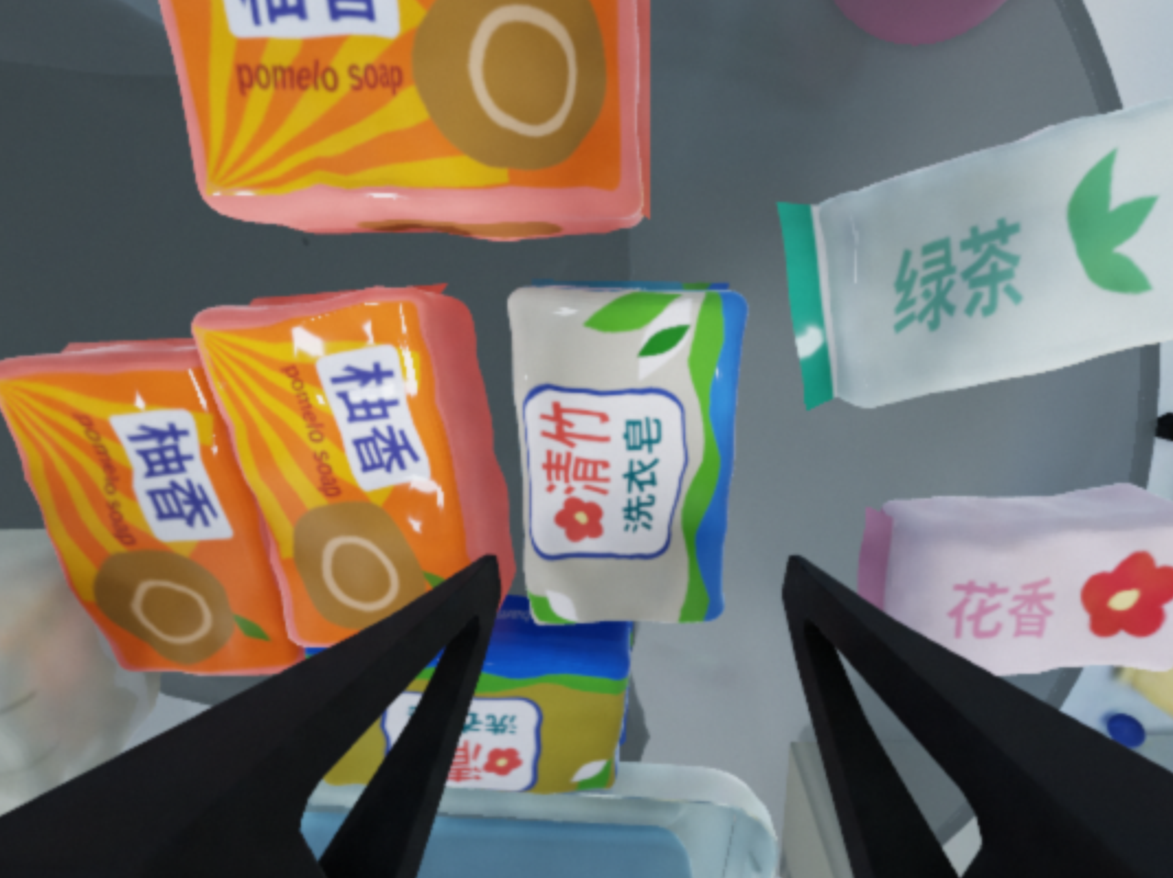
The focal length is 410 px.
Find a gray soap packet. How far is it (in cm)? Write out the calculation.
Pixel: (596, 543)
Edges: (628, 280), (628, 621)
Size in pixels = 621 - 280 = 341 px
Actual size ≈ 10.5 cm
Distance = focal length * actual size / size in pixels = 410 * 10.5 / 341 = 12.6 cm
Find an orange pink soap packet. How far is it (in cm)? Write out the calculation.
Pixel: (108, 415)
Edges: (82, 342), (211, 673)
Size in pixels = sqrt((211 - 82)^2 + (673 - 342)^2) = 355 px
Actual size ≈ 10.7 cm
Distance = focal length * actual size / size in pixels = 410 * 10.7 / 355 = 12.4 cm
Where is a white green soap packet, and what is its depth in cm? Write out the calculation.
Pixel: (1051, 268)
Edges: (983, 149), (1039, 372)
Size in pixels = sqrt((1039 - 983)^2 + (372 - 149)^2) = 230 px
Actual size ≈ 6.2 cm
Distance = focal length * actual size / size in pixels = 410 * 6.2 / 230 = 11.1 cm
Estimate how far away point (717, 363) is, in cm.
11.4
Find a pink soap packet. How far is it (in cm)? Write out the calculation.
Pixel: (934, 569)
Edges: (1029, 496), (1034, 673)
Size in pixels = sqrt((1034 - 1029)^2 + (673 - 496)^2) = 177 px
Actual size ≈ 6.2 cm
Distance = focal length * actual size / size in pixels = 410 * 6.2 / 177 = 14.4 cm
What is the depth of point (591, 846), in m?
0.182
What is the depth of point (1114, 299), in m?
0.112
